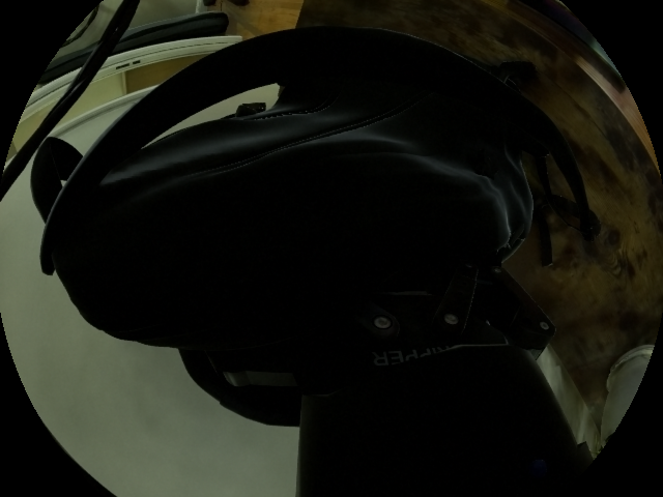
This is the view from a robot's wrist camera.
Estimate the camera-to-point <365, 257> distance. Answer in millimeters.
71

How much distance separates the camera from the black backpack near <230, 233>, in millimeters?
47

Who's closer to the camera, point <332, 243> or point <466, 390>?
point <466, 390>

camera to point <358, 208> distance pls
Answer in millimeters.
73

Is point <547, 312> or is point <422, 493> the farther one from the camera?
point <547, 312>

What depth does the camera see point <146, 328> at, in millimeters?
36

